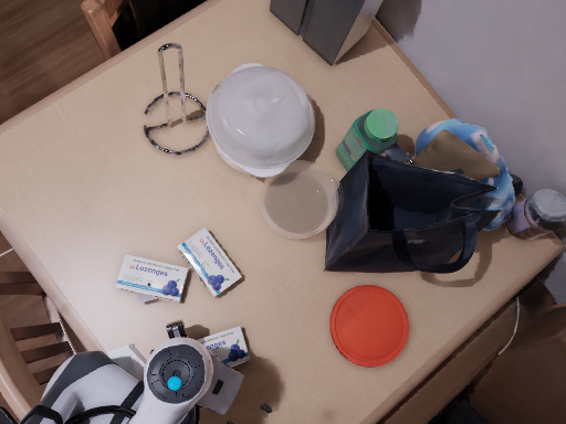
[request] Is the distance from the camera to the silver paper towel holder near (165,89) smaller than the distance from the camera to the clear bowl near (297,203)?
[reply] yes
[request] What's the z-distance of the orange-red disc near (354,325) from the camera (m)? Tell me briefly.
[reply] It's 1.078 meters away.
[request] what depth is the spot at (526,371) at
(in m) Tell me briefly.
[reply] Around 1.171 meters.
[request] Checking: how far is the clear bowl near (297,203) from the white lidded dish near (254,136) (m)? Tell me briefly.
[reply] My estimate is 0.192 meters.
